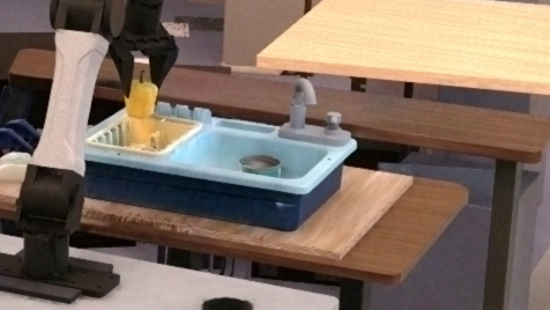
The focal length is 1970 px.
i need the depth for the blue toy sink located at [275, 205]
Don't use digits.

ten feet

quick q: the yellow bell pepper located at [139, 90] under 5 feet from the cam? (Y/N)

N

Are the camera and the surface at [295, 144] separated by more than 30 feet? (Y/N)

N

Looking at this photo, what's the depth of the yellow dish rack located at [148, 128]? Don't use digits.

ten feet

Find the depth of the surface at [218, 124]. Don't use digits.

ten feet

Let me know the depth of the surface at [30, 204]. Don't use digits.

nine feet

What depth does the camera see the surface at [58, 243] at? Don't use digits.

nine feet

